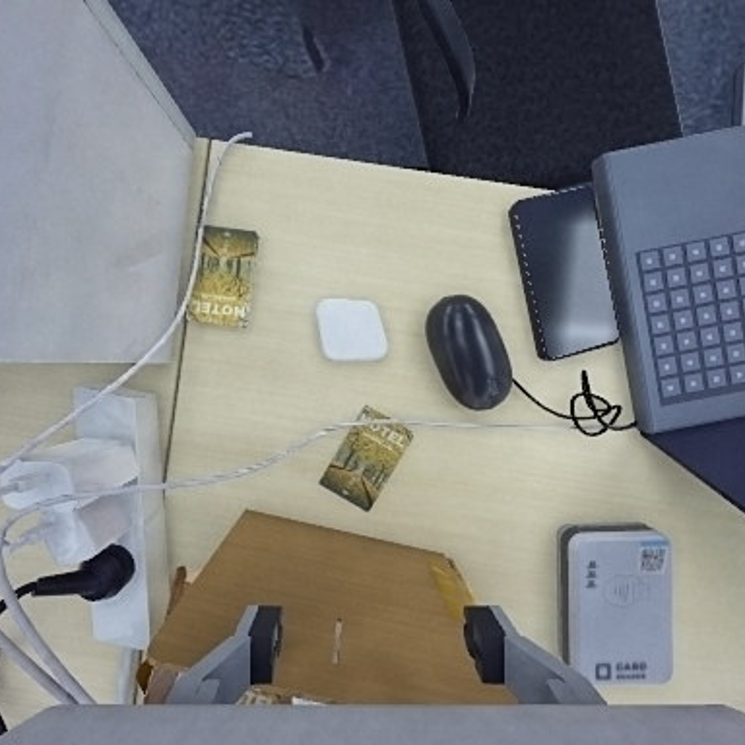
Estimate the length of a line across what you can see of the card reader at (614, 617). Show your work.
Real span ≈ 13.4 cm
Edges: (614, 522), (614, 684)
Apparent span = 684 - 522 = 162 px
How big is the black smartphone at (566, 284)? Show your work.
Real span ≈ 14.0 cm
Edges: (549, 194), (580, 352)
Apparent span = sqrt((580 - 549)^2 + (352 - 194)^2) = 161 px
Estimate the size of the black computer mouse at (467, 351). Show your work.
Real span ≈ 10.2 cm
Edges: (446, 297), (491, 409)
Apparent span = sqrt((491 - 446)^2 + (409 - 297)^2) = 121 px
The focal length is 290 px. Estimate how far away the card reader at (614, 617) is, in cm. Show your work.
Distance from the camera = focal length * real span / apparent span = 290 * 13.4 / 162 = 24.0 cm
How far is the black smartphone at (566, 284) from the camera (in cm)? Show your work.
Distance from the camera = focal length * real span / apparent span = 290 * 14.0 / 161 = 25.2 cm
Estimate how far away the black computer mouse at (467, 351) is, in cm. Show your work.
Distance from the camera = focal length * real span / apparent span = 290 * 10.2 / 121 = 24.4 cm
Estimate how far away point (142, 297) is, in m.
0.223
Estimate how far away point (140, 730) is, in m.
0.072
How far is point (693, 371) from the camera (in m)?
0.250
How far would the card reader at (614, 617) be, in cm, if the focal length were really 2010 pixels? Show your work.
Distance from the camera = focal length * real span / apparent span = 2010 * 13.4 / 162 = 166.3 cm
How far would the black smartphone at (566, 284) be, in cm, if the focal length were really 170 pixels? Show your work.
Distance from the camera = focal length * real span / apparent span = 170 * 14.0 / 161 = 14.8 cm
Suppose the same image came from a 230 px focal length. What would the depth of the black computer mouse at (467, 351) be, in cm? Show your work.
Distance from the camera = focal length * real span / apparent span = 230 * 10.2 / 121 = 19.4 cm
